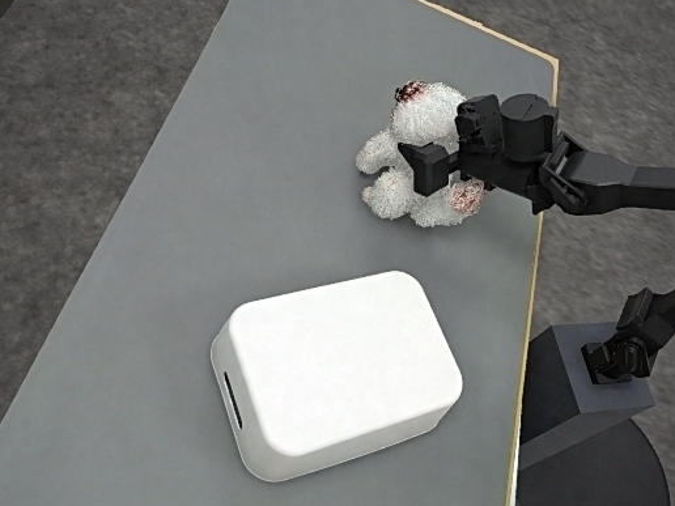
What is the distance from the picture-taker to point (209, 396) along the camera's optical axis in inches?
34.60

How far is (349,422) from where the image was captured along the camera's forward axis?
81.4 centimetres

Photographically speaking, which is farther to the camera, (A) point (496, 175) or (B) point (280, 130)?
(B) point (280, 130)

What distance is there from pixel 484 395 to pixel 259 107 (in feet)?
1.826

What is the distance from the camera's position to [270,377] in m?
0.813

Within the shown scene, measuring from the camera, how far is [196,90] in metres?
1.113

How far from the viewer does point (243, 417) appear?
32.47 inches

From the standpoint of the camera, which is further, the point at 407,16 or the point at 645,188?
the point at 407,16

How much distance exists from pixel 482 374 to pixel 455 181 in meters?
0.338

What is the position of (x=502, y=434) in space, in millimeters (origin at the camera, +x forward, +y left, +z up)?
(971, -227, -249)

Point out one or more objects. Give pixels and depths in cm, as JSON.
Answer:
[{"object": "white container", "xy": [377, 387], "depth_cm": 84.8}]

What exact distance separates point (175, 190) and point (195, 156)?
68 mm

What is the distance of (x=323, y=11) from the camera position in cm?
129.0

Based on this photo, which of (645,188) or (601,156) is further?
(601,156)

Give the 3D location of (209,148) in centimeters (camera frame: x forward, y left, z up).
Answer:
(106.6, 18.8, 15.4)

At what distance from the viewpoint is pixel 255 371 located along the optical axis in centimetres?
81.1

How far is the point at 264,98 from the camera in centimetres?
114.6

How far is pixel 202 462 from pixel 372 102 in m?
0.661
